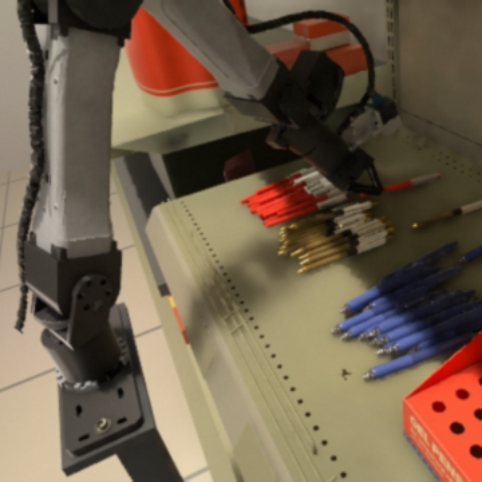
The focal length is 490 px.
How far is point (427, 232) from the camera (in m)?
0.69
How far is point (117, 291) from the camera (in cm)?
48.3
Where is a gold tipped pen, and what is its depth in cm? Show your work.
Pixel: (326, 240)
Edges: (294, 254), (385, 217)
Size in pixels = sqrt((385 - 294)^2 + (254 - 217)^2) = 98 px
Physical size ≈ 14.5 cm
Depth = focal length * physical size / size in pixels = 490 * 14.5 / 98 = 72.5 cm
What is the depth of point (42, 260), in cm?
44.5
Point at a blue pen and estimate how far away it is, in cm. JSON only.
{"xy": [354, 319], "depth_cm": 55.3}
